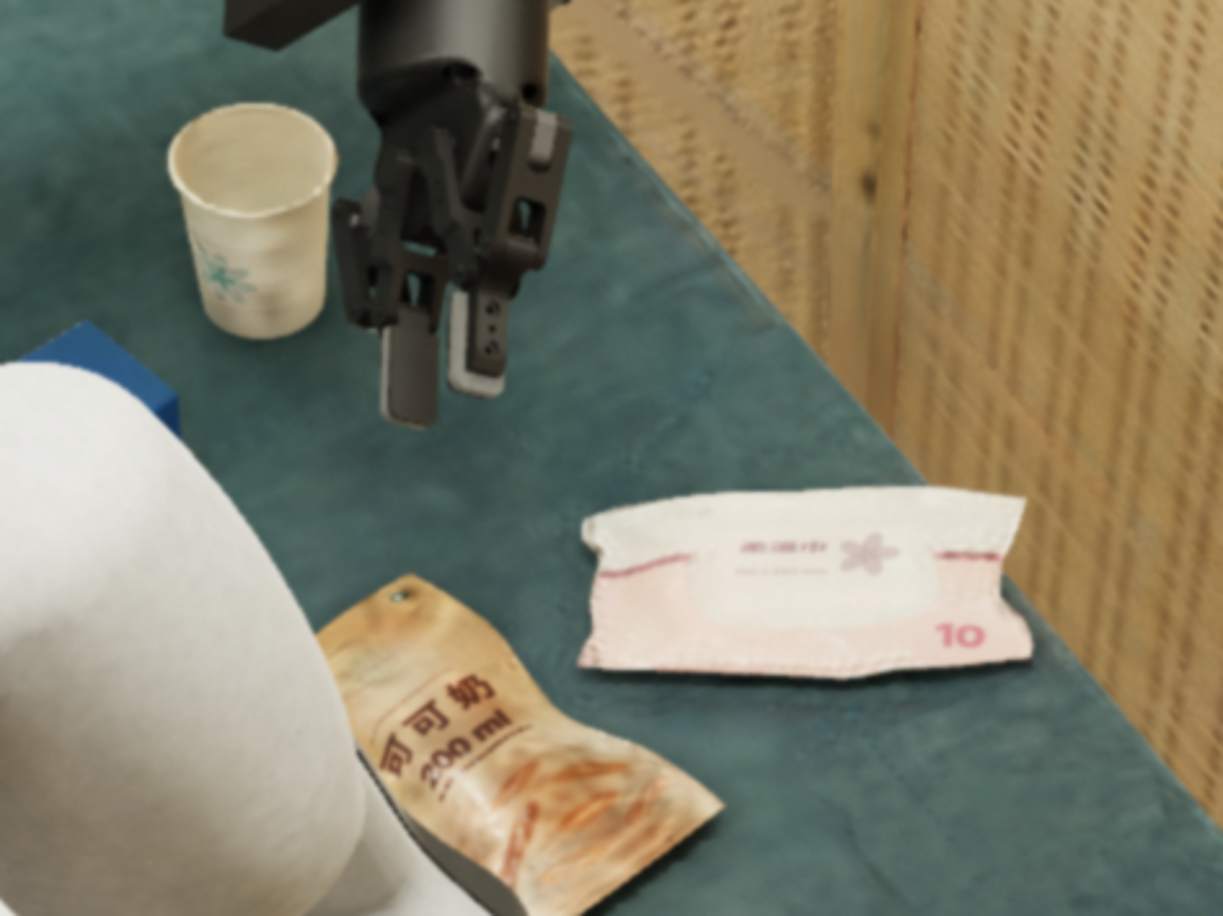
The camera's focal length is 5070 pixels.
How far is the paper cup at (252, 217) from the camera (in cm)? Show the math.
Physical size ~ 10.3 cm
Opposite edges: (252, 103), (252, 338)
Apparent size = 338 - 103 = 235 px
Depth = focal length * physical size / apparent size = 5070 * 10.3 / 235 = 222.2 cm
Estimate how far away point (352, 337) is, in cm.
223.2
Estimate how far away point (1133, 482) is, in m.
2.69
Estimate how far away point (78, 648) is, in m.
1.26
